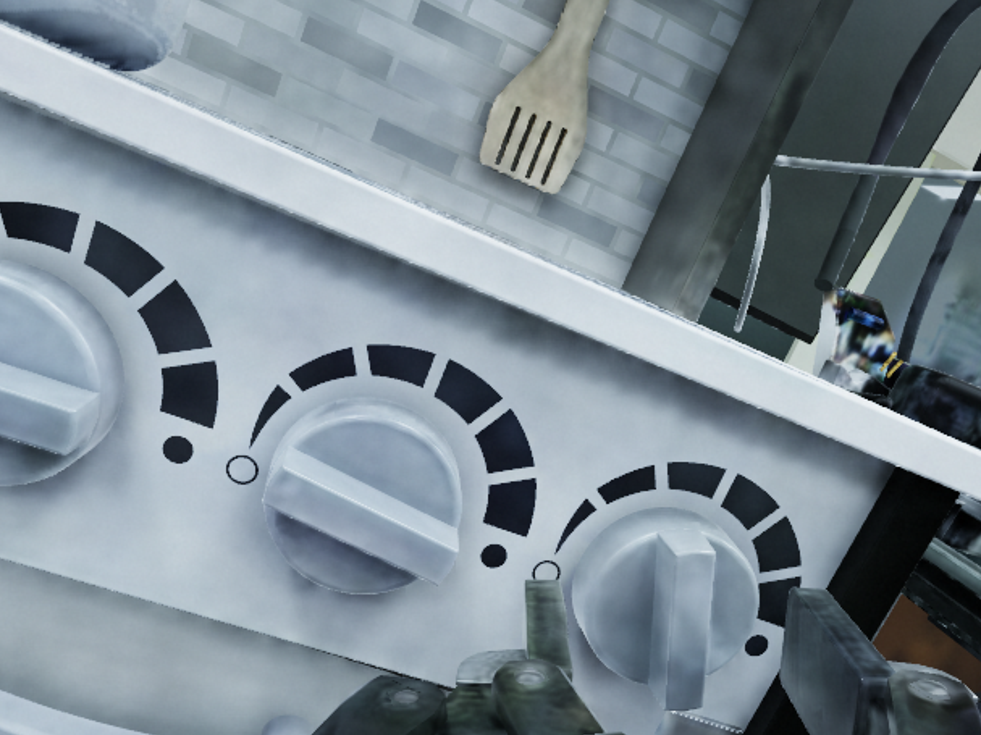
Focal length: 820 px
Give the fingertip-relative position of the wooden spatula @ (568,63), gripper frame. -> Left: 11 millimeters / up: 157 millimeters / forward: 272 millimeters.
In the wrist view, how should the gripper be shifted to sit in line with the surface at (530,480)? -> Left: 29 millimeters / up: 25 millimeters.
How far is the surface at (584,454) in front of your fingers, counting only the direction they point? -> About 18 millimeters.
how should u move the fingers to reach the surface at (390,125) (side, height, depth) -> Left: 97 millimeters / up: 130 millimeters / forward: 273 millimeters.
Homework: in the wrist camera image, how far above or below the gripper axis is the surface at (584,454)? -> Up: 31 millimeters.
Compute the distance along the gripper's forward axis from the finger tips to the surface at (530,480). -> About 17 millimeters.
